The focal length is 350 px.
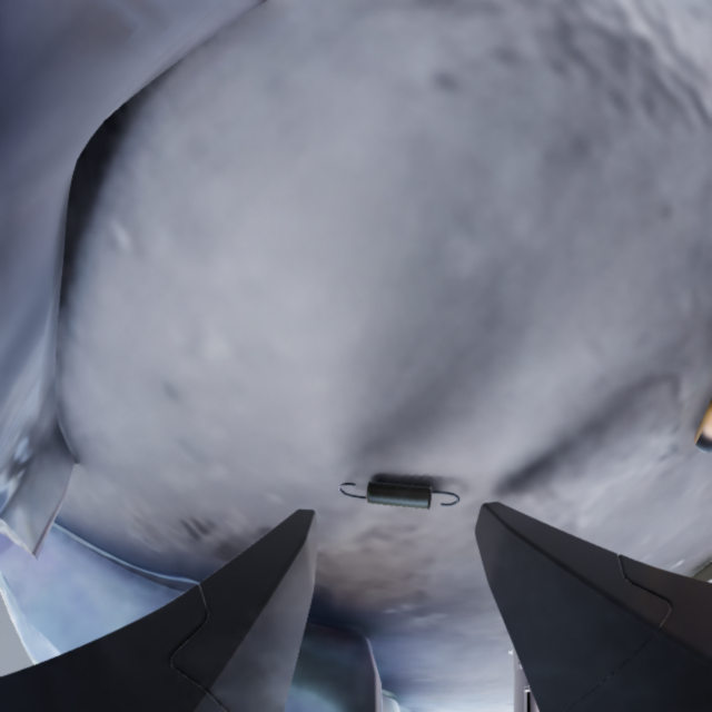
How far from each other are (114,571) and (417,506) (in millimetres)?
225

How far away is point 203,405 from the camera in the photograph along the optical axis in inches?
3.09

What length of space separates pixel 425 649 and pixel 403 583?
0.316 feet

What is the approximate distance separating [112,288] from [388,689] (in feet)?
1.350

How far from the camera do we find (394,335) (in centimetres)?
6.3

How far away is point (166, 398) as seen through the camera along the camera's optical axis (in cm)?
7.9

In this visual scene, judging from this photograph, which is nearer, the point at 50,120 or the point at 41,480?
the point at 50,120

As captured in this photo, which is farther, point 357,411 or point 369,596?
point 369,596

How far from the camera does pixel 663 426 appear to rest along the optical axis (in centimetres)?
6.1

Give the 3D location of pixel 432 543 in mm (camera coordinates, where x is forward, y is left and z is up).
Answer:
(91, -22, -55)

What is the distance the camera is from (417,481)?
79mm

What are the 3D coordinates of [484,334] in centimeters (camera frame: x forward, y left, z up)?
(6.0, -2.3, 0.4)

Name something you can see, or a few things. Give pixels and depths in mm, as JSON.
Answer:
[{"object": "small dark metal spring", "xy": [385, 490], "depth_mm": 78}]

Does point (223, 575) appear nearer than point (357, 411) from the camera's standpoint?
Yes

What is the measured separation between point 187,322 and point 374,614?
0.452 ft

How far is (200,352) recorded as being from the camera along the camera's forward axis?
7.1 cm

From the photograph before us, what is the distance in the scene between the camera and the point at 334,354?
0.219 ft

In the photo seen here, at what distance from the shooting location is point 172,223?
5.8cm
